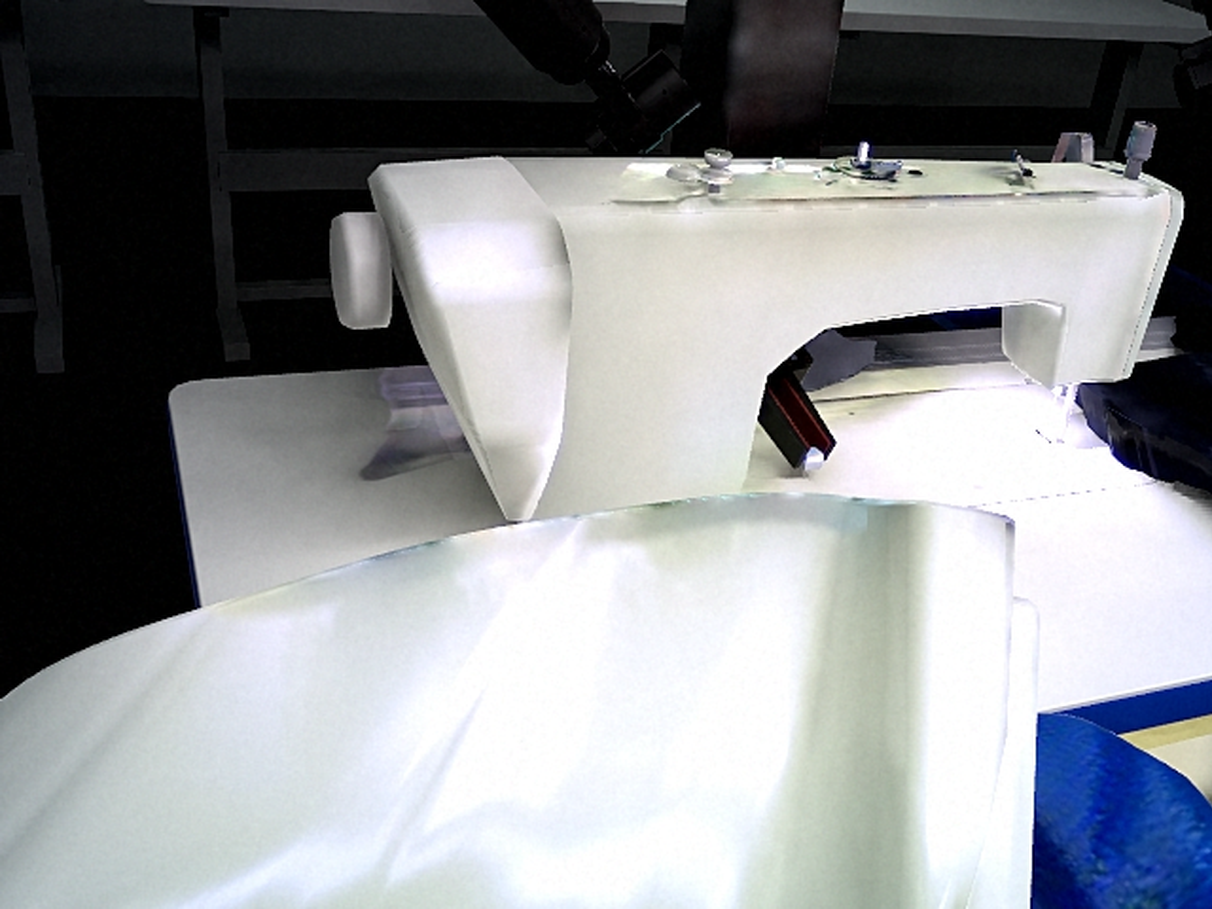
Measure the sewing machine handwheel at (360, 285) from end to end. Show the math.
Real size ≈ 7.1 cm
Edges: (360, 212), (360, 329)
Size in the image = 329 − 212 = 117 px
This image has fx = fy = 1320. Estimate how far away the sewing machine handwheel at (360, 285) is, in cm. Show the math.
Distance from the camera = focal length × real size ÷ size in the image = 1320 × 7.1 ÷ 117 = 80.1 cm
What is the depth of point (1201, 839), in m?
0.62
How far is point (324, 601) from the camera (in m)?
0.44
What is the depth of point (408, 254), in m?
0.75
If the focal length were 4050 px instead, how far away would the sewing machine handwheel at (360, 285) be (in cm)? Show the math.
Distance from the camera = focal length × real size ÷ size in the image = 4050 × 7.1 ÷ 117 = 245.8 cm
